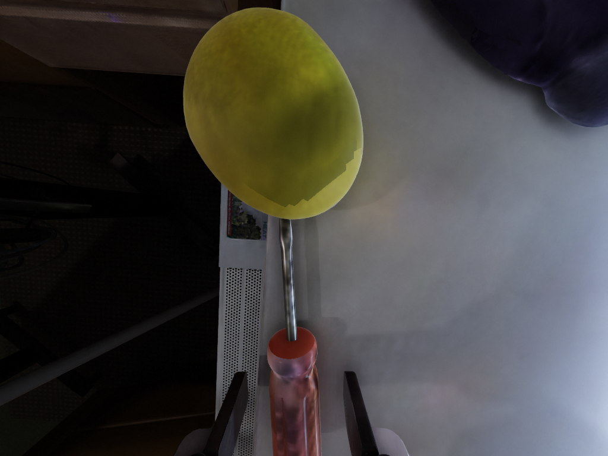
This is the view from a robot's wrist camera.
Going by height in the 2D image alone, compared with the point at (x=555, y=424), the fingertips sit higher.
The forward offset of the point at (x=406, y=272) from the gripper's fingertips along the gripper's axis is 6 mm.
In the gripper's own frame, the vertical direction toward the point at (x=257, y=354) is down.
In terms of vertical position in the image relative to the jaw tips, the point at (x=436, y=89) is further up.
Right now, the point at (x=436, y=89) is 200 mm from the gripper tips.
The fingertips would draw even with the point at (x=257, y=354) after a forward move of 174 mm.
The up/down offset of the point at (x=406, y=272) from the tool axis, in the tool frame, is 69 mm up.
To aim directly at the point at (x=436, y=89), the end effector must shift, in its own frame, up.
